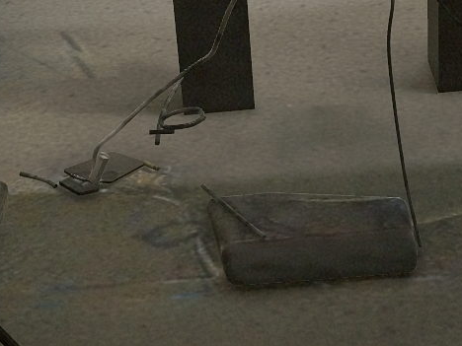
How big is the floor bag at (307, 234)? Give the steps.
Real span ~ 32.9 cm
Edge pixels: (215, 241), (412, 227)
Span in the image = sqrt((412 - 215)**2 + (241 - 227)**2) = 197 px
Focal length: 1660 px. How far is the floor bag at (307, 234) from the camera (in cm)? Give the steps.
Distance = focal length * real span / span in the image = 1660 * 32.9 / 197 = 277.2 cm
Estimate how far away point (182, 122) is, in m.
3.240
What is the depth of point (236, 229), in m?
2.803
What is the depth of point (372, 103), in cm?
323.2
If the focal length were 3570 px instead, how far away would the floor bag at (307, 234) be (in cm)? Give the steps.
Distance = focal length * real span / span in the image = 3570 * 32.9 / 197 = 596.2 cm
